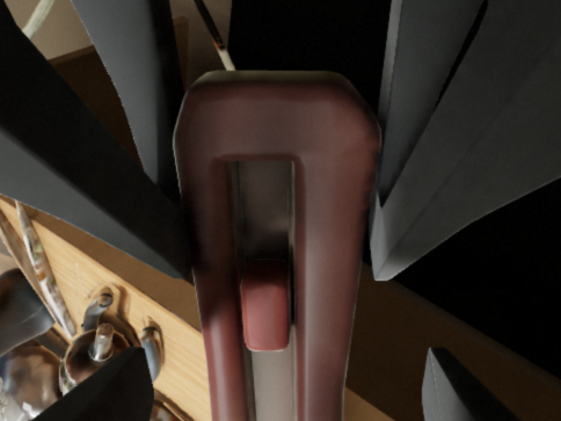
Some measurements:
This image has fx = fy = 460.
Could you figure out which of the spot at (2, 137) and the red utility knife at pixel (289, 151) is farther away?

The red utility knife at pixel (289, 151)

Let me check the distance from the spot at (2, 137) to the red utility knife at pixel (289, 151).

0.04 m

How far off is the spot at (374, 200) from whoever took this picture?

0.09 m

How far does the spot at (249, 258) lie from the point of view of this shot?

0.09 m

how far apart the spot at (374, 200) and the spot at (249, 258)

0.03 m

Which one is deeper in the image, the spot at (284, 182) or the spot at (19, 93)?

The spot at (284, 182)

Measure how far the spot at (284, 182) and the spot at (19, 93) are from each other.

0.05 m

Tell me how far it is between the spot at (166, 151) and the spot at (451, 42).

0.05 m

